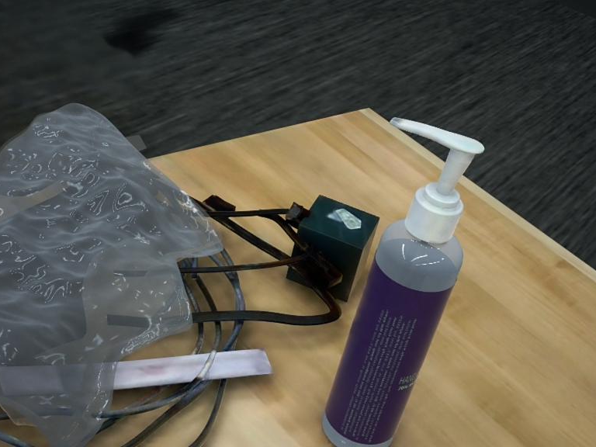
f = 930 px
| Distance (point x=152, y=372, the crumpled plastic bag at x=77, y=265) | 80mm |
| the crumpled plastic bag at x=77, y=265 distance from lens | 564mm |
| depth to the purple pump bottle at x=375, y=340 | 519mm |
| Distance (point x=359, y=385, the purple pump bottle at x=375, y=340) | 36mm |
